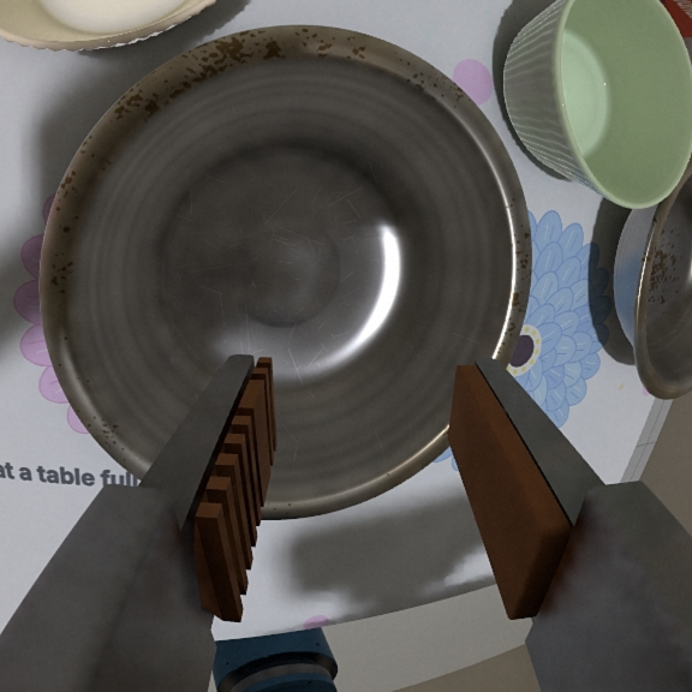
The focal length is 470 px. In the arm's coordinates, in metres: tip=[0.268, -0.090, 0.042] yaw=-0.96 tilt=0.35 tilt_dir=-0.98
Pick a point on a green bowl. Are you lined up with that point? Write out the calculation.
Green bowl: at (576, 114)
Going straight down, the gripper lands at: (244, 254)
Gap right in the image ≈ 0.186 m
Gap up in the image ≈ 0.079 m
Image right, in the arm's axes = (cos(yaw), sin(yaw)) = (cos(-0.96), sin(-0.96)) = (0.574, -0.819)
Image up, in the arm's axes = (-sin(yaw), cos(yaw)) = (0.819, 0.574)
Move = gap right × image right + gap up × image up = 0.186 × (0.574, -0.819) + 0.079 × (0.819, 0.574) = (0.171, -0.107) m
Goal = tip + move = (0.268, -0.090) + (0.171, -0.107) = (0.439, -0.197) m
Distance to move = √(0.171² + (-0.107)²) = 0.202 m
Lined up (within 0.02 m)? 0.202 ≥ 0.02, so no
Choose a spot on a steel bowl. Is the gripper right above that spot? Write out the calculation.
Steel bowl: at (685, 278)
Going straight down, the gripper lands at: (244, 254)
Gap right in the image ≈ 0.349 m
Gap up in the image ≈ -0.026 m
Image right, in the arm's axes = (cos(yaw), sin(yaw)) = (cos(-0.96), sin(-0.96)) = (0.574, -0.819)
Image up, in the arm's axes = (-sin(yaw), cos(yaw)) = (0.819, 0.574)
Move = gap right × image right + gap up × image up = 0.349 × (0.574, -0.819) + (-0.026) × (0.819, 0.574) = (0.179, -0.301) m
Goal = tip + move = (0.268, -0.090) + (0.179, -0.301) = (0.447, -0.391) m
Distance to move = √(0.179² + (-0.301)²) = 0.350 m
Lined up (within 0.02 m)? 0.350 ≥ 0.02, so no
